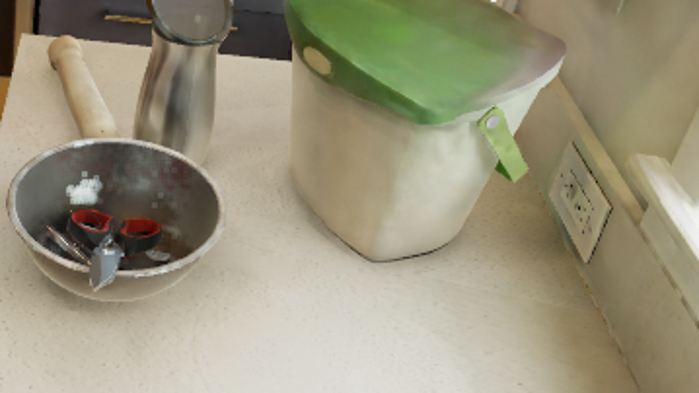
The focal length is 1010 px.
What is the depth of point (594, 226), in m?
1.036
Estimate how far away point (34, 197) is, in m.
0.960
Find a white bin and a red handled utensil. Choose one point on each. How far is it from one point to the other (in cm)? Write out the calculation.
White bin: at (429, 98), depth ~ 89.2 cm
Red handled utensil: at (100, 240), depth ~ 90.0 cm
Difference across the image ~ 31.7 cm
Depth difference = 90.0 - 89.2 = 0.8 cm
Total distance = sqrt(difference across the image**2 + depth difference**2) = sqrt(31.7**2 + 0.8**2) = 31.7 cm
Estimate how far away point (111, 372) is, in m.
0.854
